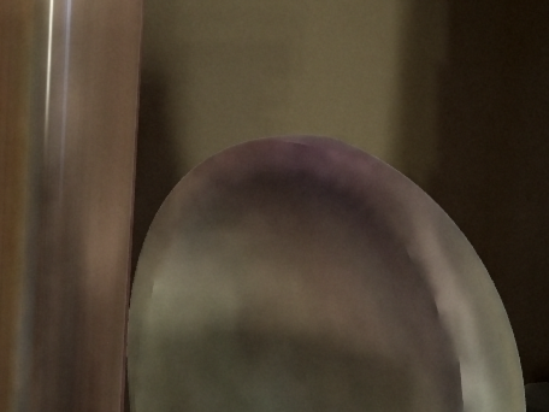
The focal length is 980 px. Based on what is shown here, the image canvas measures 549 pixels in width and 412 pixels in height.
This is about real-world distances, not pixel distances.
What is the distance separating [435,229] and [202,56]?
0.343m

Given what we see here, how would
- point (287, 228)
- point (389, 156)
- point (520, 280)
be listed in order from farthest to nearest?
point (389, 156) > point (520, 280) > point (287, 228)

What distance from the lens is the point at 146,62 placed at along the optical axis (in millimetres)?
454

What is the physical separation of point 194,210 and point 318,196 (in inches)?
0.70

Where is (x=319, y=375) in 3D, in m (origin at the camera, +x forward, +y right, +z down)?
(0.124, 0.006, 0.021)

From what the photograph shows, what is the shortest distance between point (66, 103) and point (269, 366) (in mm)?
50

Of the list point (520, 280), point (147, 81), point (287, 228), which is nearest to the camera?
point (287, 228)

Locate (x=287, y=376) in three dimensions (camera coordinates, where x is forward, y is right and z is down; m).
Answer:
(0.127, 0.002, 0.022)

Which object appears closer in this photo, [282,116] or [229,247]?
[229,247]

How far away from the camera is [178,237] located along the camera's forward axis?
124mm

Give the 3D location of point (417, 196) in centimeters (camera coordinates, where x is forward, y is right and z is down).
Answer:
(10.5, 1.5, -0.1)

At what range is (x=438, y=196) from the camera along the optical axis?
379 mm

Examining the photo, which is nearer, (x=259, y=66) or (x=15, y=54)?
(x=15, y=54)

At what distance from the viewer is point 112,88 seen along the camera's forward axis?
0.151m

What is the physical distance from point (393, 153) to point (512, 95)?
53 millimetres

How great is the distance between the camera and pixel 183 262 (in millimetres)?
126

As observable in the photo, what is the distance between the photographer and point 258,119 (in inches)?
16.62

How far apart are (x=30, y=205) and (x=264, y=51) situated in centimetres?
28.2

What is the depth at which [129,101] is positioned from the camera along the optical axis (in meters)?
0.155

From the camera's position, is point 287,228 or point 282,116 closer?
point 287,228

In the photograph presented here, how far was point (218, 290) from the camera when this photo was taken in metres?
0.127

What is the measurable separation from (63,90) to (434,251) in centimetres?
6.7

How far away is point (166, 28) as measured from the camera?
44.6 centimetres
